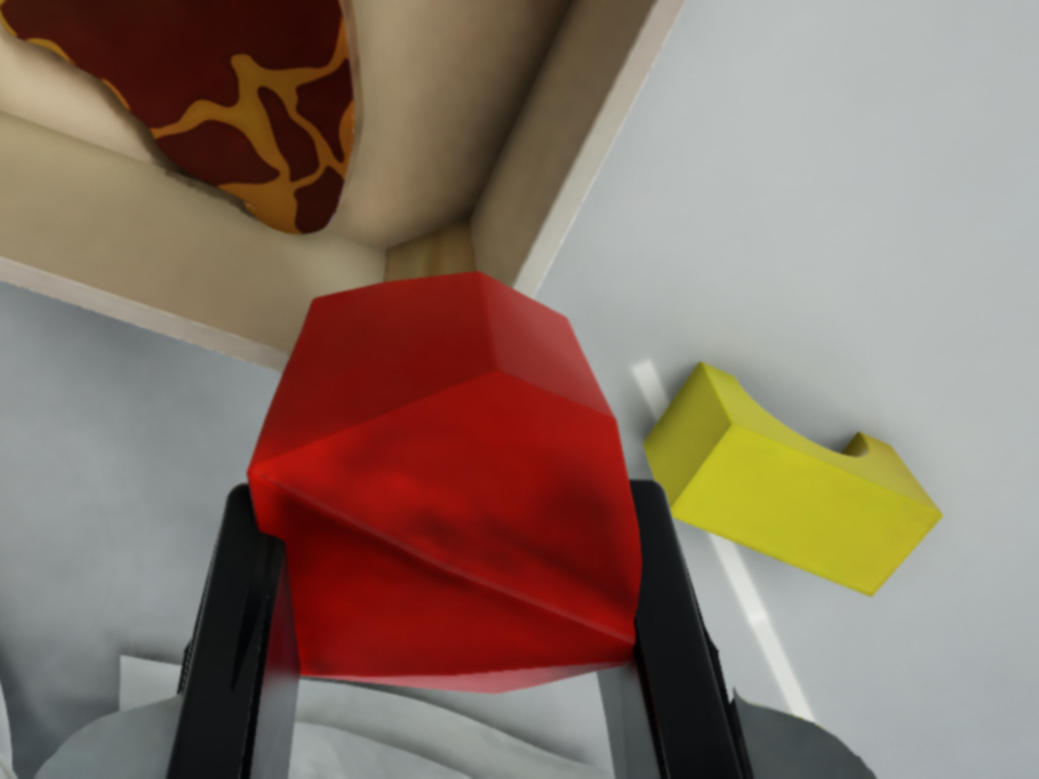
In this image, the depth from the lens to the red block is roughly 10 centimetres.
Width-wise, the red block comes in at 4 centimetres.
